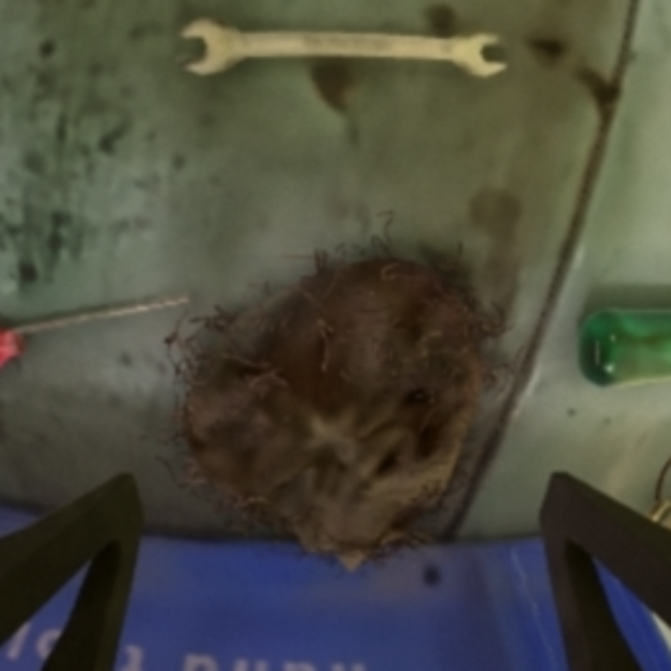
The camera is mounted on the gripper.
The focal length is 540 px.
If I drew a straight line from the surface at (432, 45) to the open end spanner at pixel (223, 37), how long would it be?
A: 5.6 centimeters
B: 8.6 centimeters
A

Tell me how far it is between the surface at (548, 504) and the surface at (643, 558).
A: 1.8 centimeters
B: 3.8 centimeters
B

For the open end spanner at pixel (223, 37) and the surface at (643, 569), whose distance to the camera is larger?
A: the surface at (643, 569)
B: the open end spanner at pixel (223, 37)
B

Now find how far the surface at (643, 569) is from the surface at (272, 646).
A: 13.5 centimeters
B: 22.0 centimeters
A

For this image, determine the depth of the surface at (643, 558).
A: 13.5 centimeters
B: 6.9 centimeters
B

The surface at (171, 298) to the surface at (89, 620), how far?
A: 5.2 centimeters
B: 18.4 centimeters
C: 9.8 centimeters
C

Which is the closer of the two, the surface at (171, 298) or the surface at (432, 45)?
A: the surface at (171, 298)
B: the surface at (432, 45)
B

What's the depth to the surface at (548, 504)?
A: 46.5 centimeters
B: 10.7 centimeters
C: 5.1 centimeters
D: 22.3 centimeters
B

